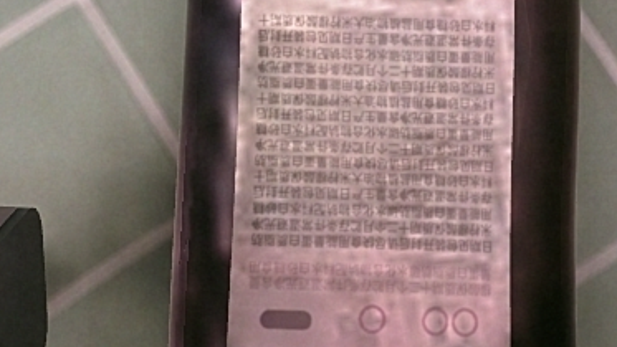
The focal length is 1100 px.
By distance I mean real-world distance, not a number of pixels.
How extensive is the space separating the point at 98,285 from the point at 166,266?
0.01 meters

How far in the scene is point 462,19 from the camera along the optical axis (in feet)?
0.54

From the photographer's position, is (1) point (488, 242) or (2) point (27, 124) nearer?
(1) point (488, 242)

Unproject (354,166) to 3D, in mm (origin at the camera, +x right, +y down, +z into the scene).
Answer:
(7, -1, 163)

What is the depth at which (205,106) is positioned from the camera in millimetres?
167

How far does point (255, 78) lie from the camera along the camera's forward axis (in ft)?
0.54

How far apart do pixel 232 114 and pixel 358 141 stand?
19 mm

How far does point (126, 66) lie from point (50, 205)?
0.03 meters

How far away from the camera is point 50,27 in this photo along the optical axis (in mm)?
208

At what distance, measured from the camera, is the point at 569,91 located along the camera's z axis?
0.17 metres

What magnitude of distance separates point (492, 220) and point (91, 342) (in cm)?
8.2

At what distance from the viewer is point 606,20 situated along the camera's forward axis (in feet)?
0.67

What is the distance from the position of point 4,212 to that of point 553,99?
3.17 inches

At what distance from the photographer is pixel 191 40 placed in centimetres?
17.1

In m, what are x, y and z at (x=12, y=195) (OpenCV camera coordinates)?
(-0.054, 0.004, 0.206)

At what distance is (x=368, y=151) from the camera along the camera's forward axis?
0.16m

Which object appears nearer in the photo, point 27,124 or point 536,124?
point 536,124

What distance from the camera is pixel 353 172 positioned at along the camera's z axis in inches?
6.41

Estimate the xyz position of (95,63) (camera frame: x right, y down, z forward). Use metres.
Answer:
(-0.040, -0.021, 0.208)
